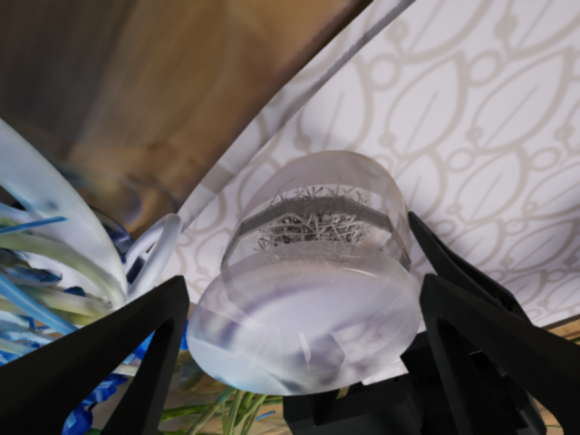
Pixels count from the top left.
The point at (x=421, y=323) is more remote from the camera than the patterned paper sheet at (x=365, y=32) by 12.7 cm.
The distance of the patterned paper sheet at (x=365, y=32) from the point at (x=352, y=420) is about 17.9 cm.
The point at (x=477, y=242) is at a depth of 19.4 cm.
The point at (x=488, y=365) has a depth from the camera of 17.3 cm.
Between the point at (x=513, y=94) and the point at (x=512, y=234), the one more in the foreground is the point at (x=513, y=94).
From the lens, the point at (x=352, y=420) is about 15.7 cm away.
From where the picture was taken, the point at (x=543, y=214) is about 17.8 cm away.
